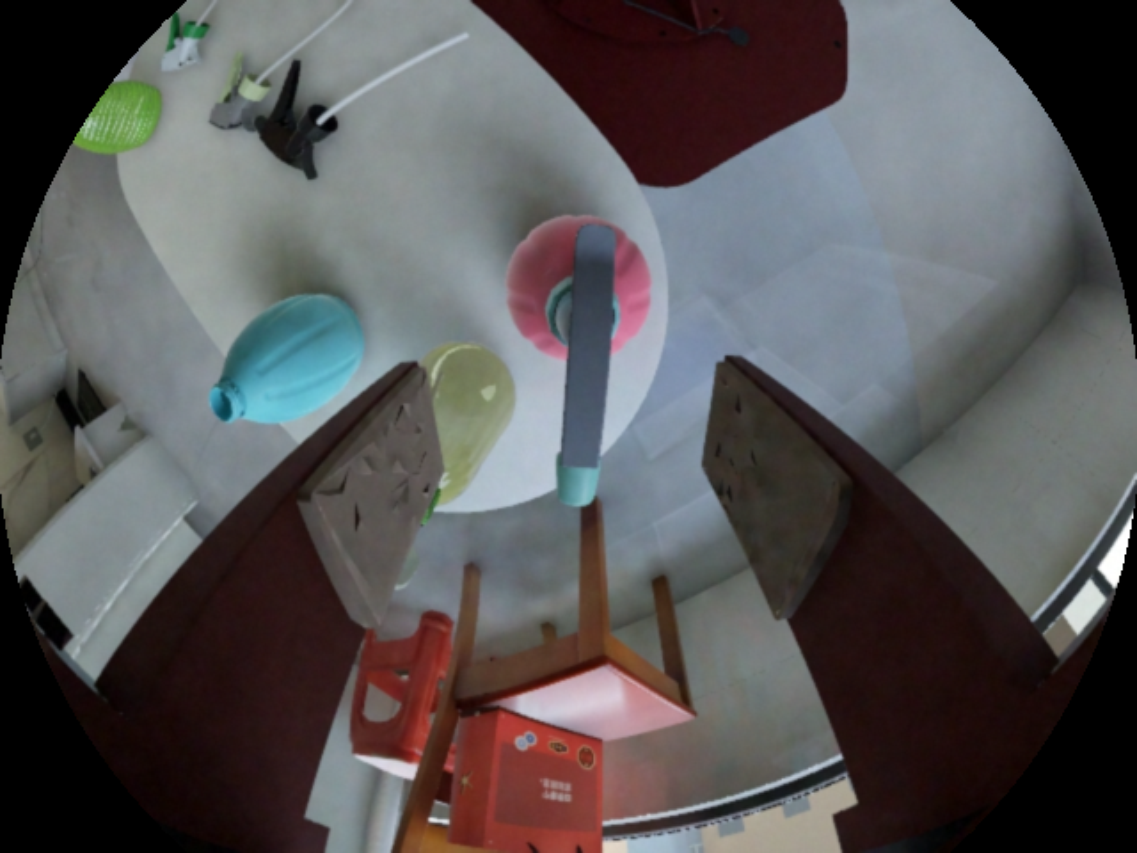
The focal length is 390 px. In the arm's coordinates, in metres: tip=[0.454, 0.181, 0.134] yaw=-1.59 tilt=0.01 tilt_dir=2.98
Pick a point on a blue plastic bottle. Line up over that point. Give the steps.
Blue plastic bottle: pixel (288, 342)
Going straight down, the gripper lands at: (569, 341)
Offset right in the image ≈ -0.182 m
Offset up in the image ≈ -0.012 m
Image right, in the arm's axes = (cos(yaw), sin(yaw)) = (cos(-1.59), sin(-1.59)) = (-0.019, -1.000)
Image up, in the arm's axes = (-sin(yaw), cos(yaw)) = (1.000, -0.019)
Move = offset right × image right + offset up × image up = -0.182 × (-0.019, -1.000) + (-0.012) × (1.000, -0.019) = (-0.009, 0.182) m
Target = tip + move = (0.454, 0.181) + (-0.009, 0.182) = (0.445, 0.363) m
Length of the move = √((-0.009)² + 0.182²) = 0.182 m
Lined up to begin with (within 0.02 m)? 0.182 ≥ 0.02, so no
